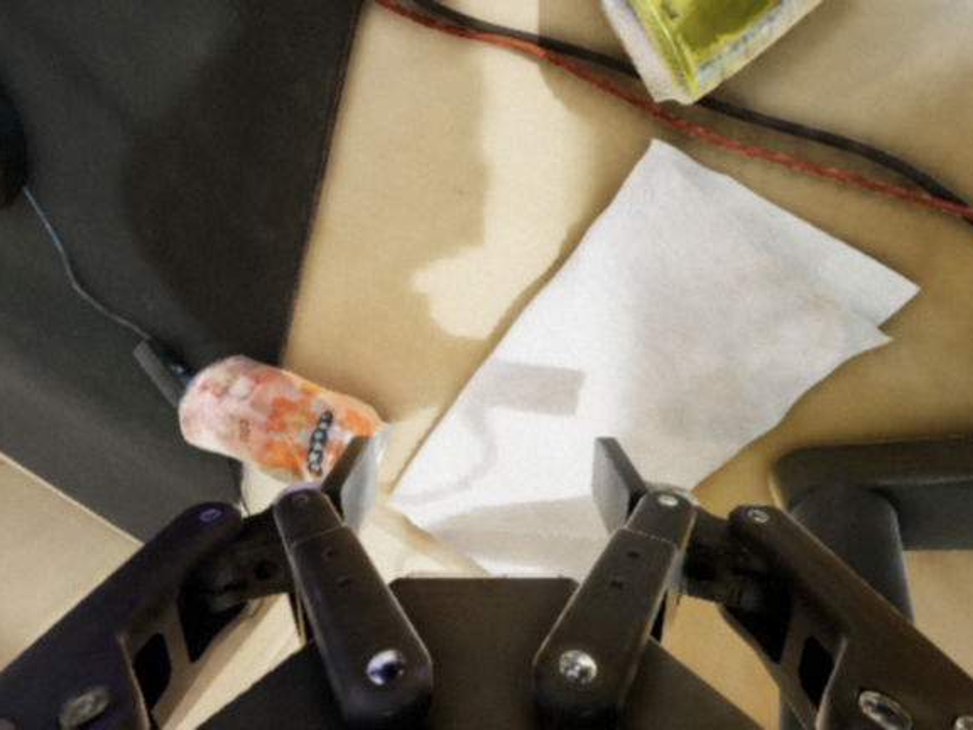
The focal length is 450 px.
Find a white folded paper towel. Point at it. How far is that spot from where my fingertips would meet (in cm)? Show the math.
Where the fingertips would meet: at (483, 451), depth ≈ 16.3 cm
White folded paper towel: at (639, 326), depth ≈ 19.4 cm
Ahead = object depth − fingertip depth = 19.4 − 16.3 = 3.1 cm
Right of the fingertips ≈ 6.6 cm
Down from the fingertips ≈ -4.7 cm
Distance = √(ahead² + right² + down²) = √(3.1² + 6.6² + (-4.7)²) = 8.7 cm
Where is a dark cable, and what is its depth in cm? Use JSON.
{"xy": [921, 179], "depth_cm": 16.8}
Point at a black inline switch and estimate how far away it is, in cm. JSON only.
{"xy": [169, 367], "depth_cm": 33.4}
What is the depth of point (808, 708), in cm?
8.2
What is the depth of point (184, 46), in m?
0.242
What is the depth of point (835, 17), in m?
0.162
